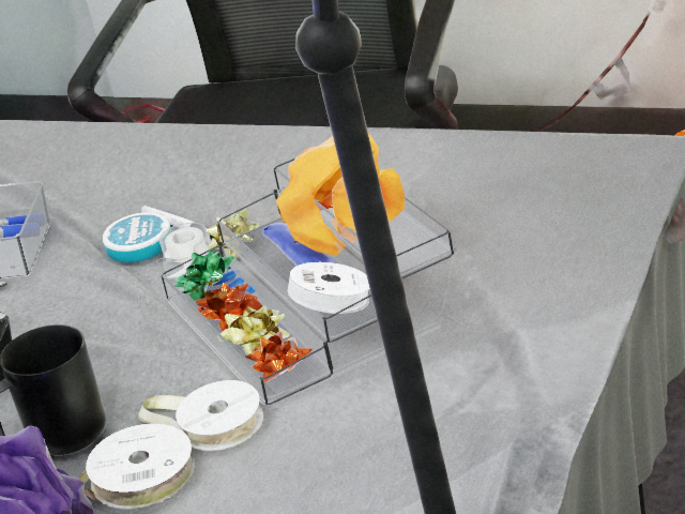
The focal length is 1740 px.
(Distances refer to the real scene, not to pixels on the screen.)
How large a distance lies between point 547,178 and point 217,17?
109.2cm

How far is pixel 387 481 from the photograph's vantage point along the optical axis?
1.568 meters

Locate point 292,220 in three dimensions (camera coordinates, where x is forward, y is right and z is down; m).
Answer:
(1.805, -0.052, -0.038)

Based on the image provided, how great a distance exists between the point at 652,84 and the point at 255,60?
82.5cm

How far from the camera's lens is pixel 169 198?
6.838 feet

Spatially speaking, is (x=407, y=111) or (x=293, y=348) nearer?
(x=293, y=348)

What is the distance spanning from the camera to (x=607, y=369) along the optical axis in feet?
5.412

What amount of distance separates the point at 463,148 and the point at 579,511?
57.3 cm

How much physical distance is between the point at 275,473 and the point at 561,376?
0.941ft

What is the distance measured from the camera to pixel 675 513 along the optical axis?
8.293 feet

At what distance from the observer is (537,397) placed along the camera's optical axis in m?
1.630

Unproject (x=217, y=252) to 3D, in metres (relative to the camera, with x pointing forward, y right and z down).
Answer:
(1.876, -0.134, -0.005)

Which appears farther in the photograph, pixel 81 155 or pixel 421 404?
pixel 81 155

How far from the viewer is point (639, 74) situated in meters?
3.331

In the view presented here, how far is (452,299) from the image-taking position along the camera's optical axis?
1.797m

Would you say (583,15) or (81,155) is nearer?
(81,155)

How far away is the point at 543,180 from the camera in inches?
77.45
